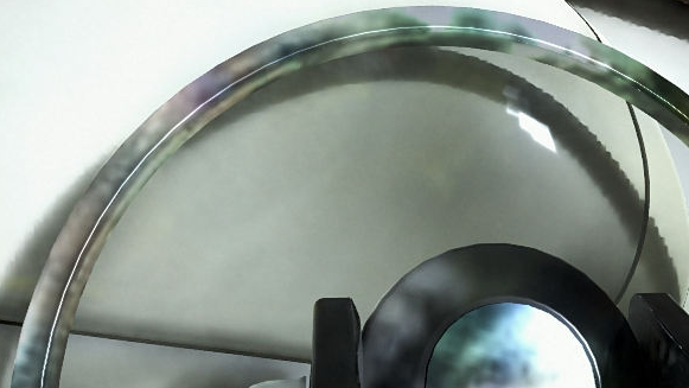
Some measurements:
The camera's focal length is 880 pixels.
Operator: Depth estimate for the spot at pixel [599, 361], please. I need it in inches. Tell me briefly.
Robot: It's 6.0 inches away.
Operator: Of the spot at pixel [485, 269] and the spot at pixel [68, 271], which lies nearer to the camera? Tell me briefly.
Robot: The spot at pixel [485, 269] is in front.
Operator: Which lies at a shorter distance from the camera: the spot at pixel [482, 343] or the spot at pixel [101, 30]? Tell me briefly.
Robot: The nearer one is the spot at pixel [482, 343].
